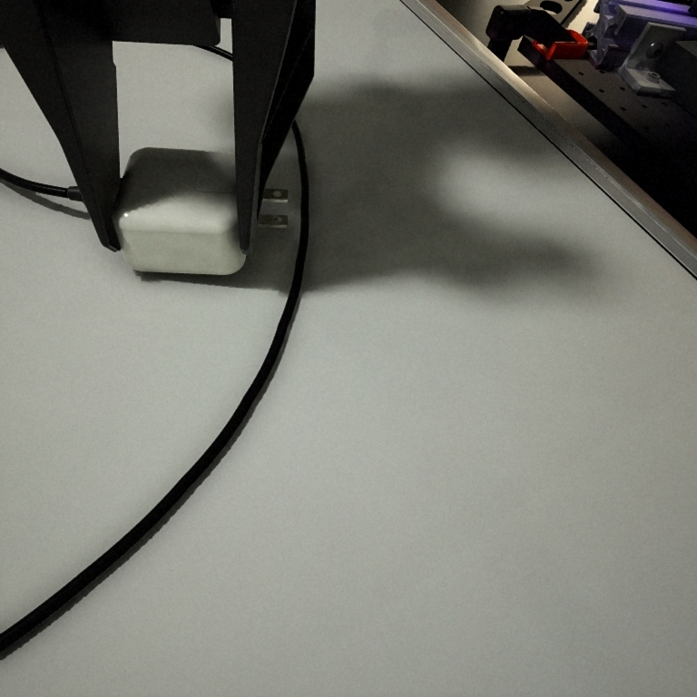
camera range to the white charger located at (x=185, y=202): 0.197 metres
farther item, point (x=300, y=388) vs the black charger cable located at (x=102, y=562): point (x=300, y=388)
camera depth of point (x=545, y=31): 0.446 metres
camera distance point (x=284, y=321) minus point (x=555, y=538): 0.028 metres
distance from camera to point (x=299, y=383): 0.198 metres
